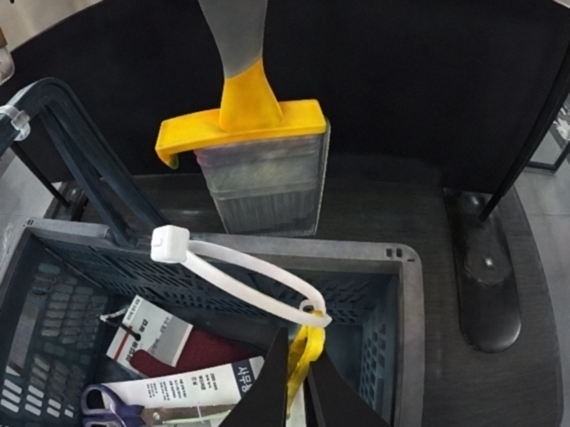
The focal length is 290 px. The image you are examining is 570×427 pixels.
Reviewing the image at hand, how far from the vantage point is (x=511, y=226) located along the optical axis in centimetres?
29.3

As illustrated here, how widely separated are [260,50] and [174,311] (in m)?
0.276

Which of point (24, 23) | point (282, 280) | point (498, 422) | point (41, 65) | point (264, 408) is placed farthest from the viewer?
point (41, 65)

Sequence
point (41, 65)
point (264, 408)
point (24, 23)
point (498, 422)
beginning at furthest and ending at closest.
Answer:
1. point (41, 65)
2. point (498, 422)
3. point (24, 23)
4. point (264, 408)

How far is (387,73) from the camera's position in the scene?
0.221m

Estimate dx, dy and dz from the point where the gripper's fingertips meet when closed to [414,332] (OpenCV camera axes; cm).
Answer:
(5.3, 0.5, 0.8)

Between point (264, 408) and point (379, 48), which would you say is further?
point (379, 48)

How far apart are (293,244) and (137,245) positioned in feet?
0.330

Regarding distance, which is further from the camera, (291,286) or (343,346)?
(343,346)

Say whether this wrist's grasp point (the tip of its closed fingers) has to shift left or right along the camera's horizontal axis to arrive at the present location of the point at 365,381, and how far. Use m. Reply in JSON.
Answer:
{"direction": "right", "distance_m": 0.057}

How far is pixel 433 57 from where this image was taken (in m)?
0.198

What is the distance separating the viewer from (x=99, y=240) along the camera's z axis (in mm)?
167

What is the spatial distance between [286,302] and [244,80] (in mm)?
169

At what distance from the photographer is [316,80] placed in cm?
24.0

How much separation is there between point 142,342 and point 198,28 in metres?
0.293

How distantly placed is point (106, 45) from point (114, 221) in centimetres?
20.1

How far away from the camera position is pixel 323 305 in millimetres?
85

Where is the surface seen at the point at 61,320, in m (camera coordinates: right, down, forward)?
(-0.215, 0.103, 0.212)

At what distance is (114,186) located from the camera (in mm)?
111

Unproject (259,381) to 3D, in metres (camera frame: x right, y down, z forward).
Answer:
(-0.007, 0.044, 0.068)

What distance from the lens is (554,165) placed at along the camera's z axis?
46.22 inches

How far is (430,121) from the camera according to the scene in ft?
0.829

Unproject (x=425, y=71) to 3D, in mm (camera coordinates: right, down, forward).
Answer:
(120, -122, 211)

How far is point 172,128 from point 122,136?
280mm

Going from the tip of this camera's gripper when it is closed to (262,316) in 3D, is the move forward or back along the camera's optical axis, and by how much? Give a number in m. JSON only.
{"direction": "forward", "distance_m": 0.159}

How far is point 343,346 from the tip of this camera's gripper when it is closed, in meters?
0.166

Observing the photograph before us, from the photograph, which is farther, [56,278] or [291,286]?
[56,278]
